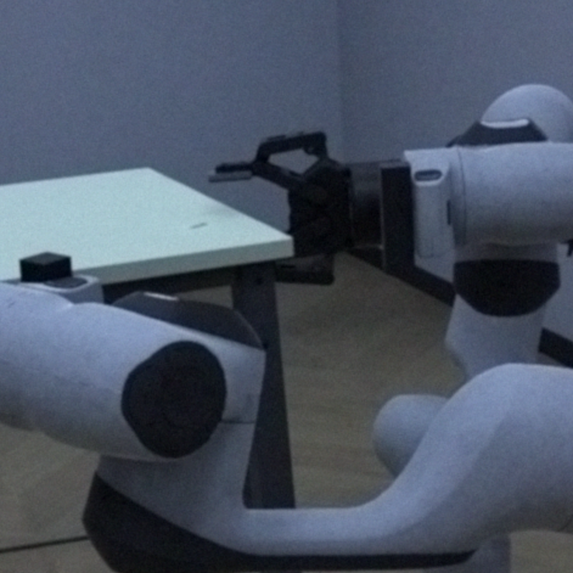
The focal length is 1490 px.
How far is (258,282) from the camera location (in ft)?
3.904

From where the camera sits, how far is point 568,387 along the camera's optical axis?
38.42 inches

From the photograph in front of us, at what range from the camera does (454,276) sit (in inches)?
55.01

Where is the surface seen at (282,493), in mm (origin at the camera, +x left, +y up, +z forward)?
(3, -172, 1238)

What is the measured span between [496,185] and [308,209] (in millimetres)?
163

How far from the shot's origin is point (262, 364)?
0.962 metres

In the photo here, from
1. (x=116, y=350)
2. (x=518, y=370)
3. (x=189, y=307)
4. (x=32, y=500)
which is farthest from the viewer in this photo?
(x=32, y=500)

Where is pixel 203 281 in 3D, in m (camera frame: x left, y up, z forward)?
(0.065, 0.004, 1.173)

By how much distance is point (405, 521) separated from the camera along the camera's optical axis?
3.160 ft

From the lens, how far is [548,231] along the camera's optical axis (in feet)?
4.170

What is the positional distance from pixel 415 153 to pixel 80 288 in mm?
404

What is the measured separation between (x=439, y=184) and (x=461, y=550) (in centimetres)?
35.0

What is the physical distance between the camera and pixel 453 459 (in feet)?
3.162

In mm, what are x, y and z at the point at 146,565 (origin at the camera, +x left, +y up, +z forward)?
(88, -174, 931)

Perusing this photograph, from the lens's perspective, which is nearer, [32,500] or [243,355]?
[243,355]

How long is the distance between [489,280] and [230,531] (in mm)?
495

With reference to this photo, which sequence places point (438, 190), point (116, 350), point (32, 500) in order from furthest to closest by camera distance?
point (32, 500) > point (438, 190) > point (116, 350)

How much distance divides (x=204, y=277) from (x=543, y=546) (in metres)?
1.366

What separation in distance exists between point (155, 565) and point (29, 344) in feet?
0.534

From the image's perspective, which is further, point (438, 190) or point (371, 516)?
point (438, 190)

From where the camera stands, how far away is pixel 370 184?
1.265 metres

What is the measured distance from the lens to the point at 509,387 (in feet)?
3.189

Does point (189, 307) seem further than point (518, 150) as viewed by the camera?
No
